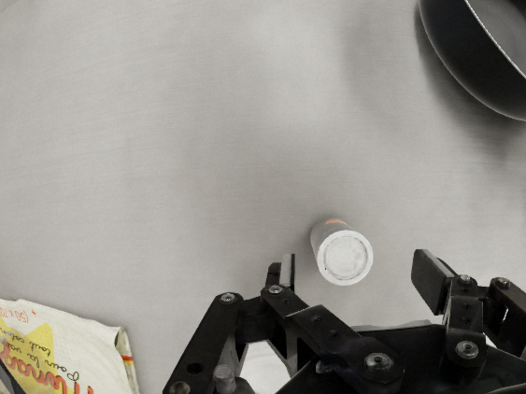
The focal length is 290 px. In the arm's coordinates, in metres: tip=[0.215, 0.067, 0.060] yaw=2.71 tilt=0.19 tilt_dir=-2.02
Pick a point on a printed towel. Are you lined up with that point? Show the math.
Printed towel: pixel (85, 381)
Spot straight below the gripper: (343, 249)
Gap right in the picture ≈ -0.349 m
Gap up in the picture ≈ -0.226 m
Picture right, in the arm's axes = (cos(yaw), sin(yaw)) = (cos(2.71), sin(2.71)) = (-0.908, 0.418)
Picture up, in the arm's axes = (-sin(yaw), cos(yaw)) = (-0.418, -0.908)
Move = gap right × picture right + gap up × picture up = -0.349 × (-0.908, 0.418) + (-0.226) × (-0.418, -0.908) = (0.411, 0.059) m
Goal = tip + move = (0.215, 0.067) + (0.411, 0.059) = (0.626, 0.126) m
Distance to move = √(0.411² + 0.059²) = 0.415 m
Lined up (within 0.02 m)? 0.415 ≥ 0.02, so no
